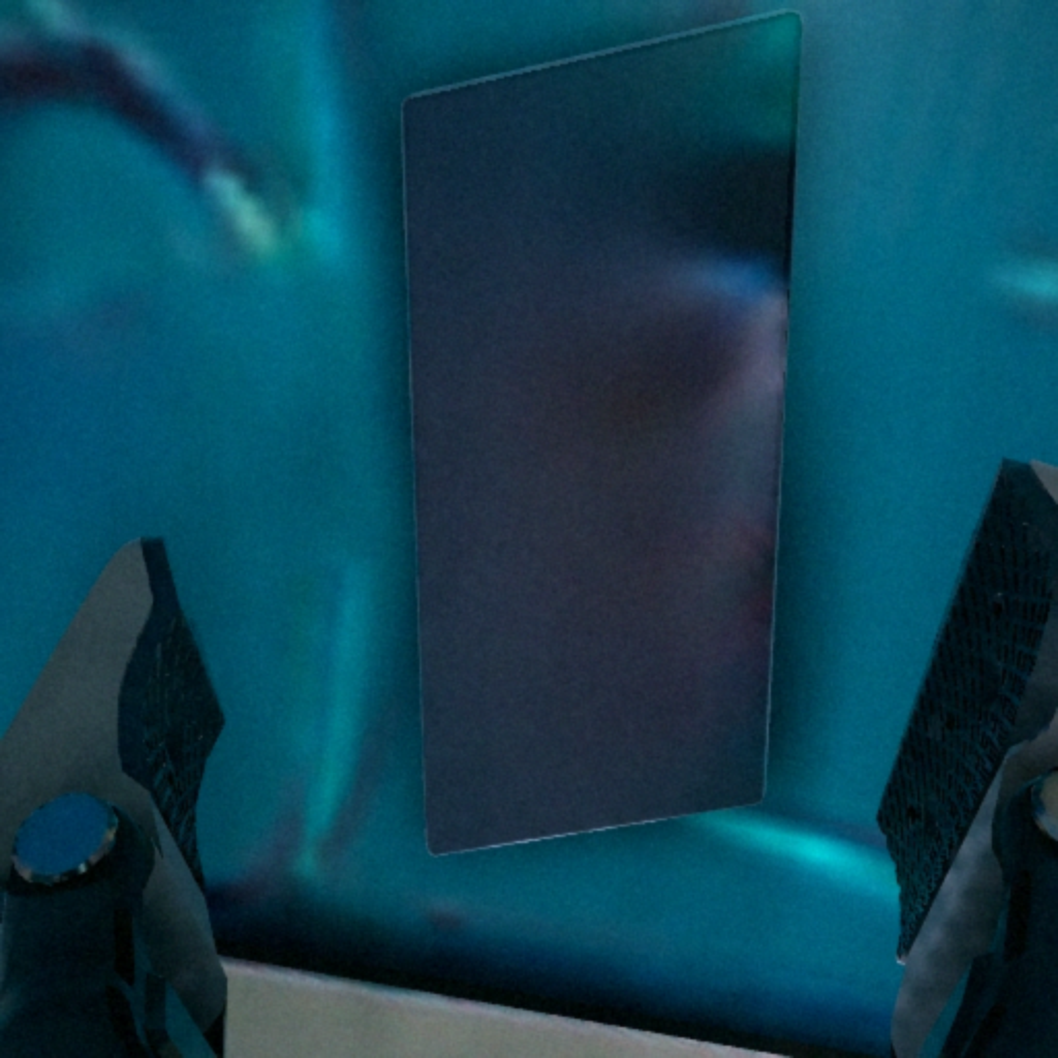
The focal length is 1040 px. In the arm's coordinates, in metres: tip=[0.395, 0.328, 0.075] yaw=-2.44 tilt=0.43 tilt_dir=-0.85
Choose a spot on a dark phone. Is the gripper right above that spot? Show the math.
Dark phone: pixel (596, 443)
Going straight down, the gripper lands at: (565, 474)
Error right in the picture: about 0.005 m
Error up in the picture: about 0.004 m
Picture right, in the arm's axes = (cos(yaw), sin(yaw)) = (cos(-2.44), sin(-2.44)) = (-0.764, -0.645)
Picture up, in the arm's axes = (-sin(yaw), cos(yaw)) = (0.645, -0.764)
Move = error right * picture right + error up * picture up = 0.005 * (-0.764, -0.645) + 0.004 * (0.645, -0.764) = (-0.001, -0.006) m
Target = tip + move = (0.395, 0.328) + (-0.001, -0.006) = (0.394, 0.322) m
Length of the move = sqrt((-0.001)^2 + (-0.006)^2) = 0.006 m
Lined up (within 0.02 m)? 0.006 < 0.02, so yes
